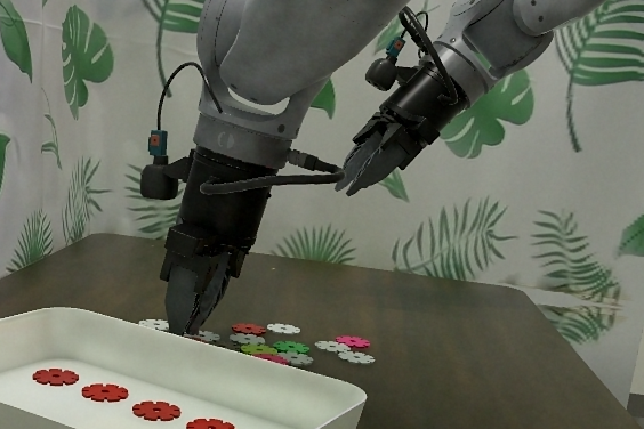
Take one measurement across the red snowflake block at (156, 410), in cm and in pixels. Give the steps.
Physical size ≈ 3.1 cm
Edge pixels: (133, 410), (180, 410)
Apparent size = 180 − 133 = 47 px
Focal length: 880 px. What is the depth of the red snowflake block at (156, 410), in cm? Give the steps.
Depth = focal length × physical size / apparent size = 880 × 3.1 / 47 = 58.0 cm
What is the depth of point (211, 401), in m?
0.611
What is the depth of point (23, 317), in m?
0.639
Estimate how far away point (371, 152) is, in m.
0.985
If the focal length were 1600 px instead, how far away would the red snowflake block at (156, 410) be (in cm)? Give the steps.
Depth = focal length × physical size / apparent size = 1600 × 3.1 / 47 = 105.5 cm
